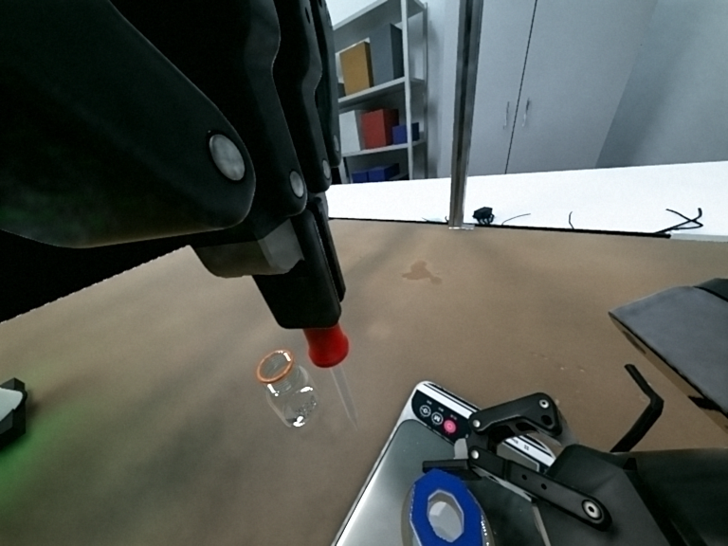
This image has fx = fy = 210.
Q1. Find the real distance, not the image one, between the clear glass bottle at pixel [285, 378] and the dropper at pixel [325, 350]. Answer in a sentence.
A1. I get 199 millimetres.

Q2. How much length does the clear glass bottle at pixel [285, 378] have? Tell me briefly.
A2. Around 108 millimetres, longest side.

Q3. Which of the dropper at pixel [325, 350] and the clear glass bottle at pixel [285, 378] is at the greater distance from the camera? Answer in a sentence.
A3. The clear glass bottle is further.

